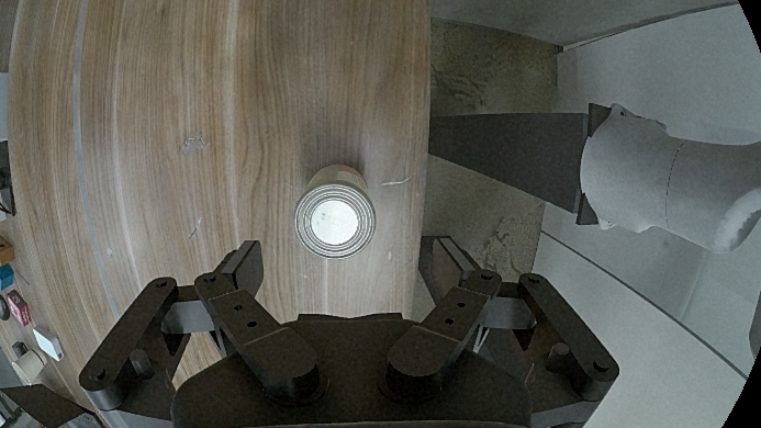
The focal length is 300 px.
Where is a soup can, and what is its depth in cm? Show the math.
Position in the image: (322, 213)
Opposite edges: (294, 225), (372, 200)
Apparent span = √((372 − 294)² + (225 − 200)²) = 82 px
True span ≈ 6.3 cm
Distance = focal length × true span / apparent span = 300 × 6.3 / 82 = 23.0 cm
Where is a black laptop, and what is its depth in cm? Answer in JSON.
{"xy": [93, 423], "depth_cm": 52.8}
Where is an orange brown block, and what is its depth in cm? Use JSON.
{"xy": [12, 252], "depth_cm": 38.7}
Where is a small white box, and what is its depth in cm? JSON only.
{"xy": [42, 337], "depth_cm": 42.5}
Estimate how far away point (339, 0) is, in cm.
27.6
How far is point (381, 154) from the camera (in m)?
0.32
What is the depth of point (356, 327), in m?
0.08
